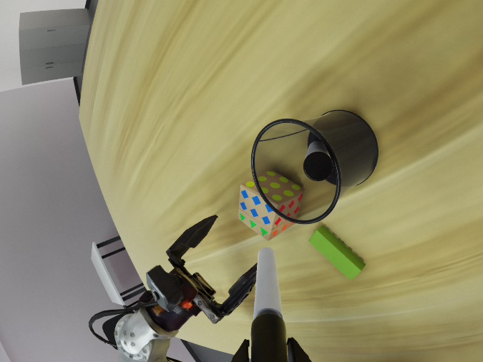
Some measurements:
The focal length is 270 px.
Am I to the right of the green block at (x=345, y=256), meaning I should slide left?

No

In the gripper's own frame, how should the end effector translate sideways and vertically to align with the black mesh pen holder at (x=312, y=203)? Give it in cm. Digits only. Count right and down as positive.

4.0, 1.4

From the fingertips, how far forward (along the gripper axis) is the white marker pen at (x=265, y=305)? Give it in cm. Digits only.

2.1

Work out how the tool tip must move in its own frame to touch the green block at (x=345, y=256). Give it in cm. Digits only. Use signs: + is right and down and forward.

8.8, 9.5, 17.1

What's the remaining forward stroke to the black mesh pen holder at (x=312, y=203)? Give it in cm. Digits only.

15.4

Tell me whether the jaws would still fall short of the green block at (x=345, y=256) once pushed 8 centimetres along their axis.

Yes

